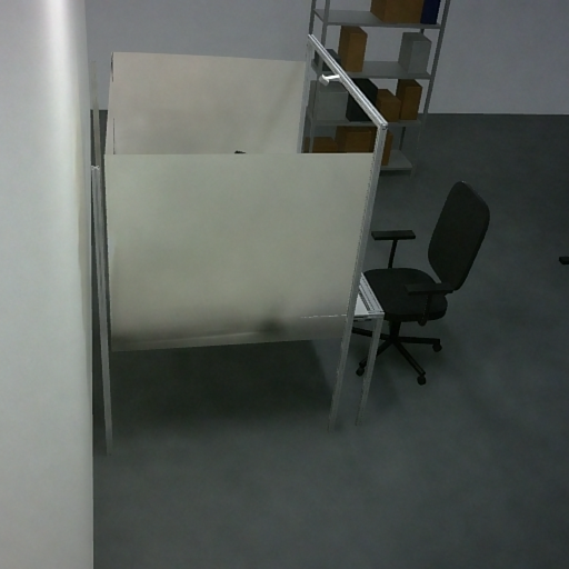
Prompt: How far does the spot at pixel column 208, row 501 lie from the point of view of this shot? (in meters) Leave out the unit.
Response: 3.58

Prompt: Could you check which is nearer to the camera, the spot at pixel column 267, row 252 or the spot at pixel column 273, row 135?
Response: spot at pixel column 267, row 252

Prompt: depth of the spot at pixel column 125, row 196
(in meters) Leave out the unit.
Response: 3.03

